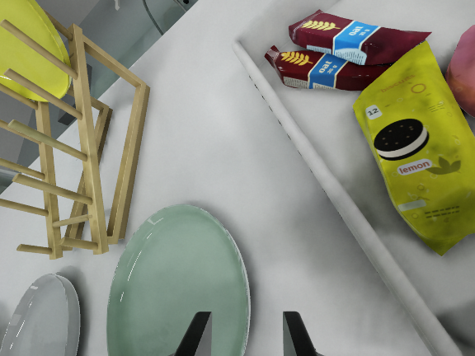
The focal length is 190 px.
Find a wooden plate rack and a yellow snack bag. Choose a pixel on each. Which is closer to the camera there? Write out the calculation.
Wooden plate rack: pixel (92, 154), depth ≈ 25.3 cm
Yellow snack bag: pixel (397, 106), depth ≈ 13.3 cm
Depths: 13.3 < 25.3
Closer: yellow snack bag
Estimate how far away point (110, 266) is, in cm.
26.8
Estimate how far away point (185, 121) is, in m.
0.29
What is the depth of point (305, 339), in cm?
6.9
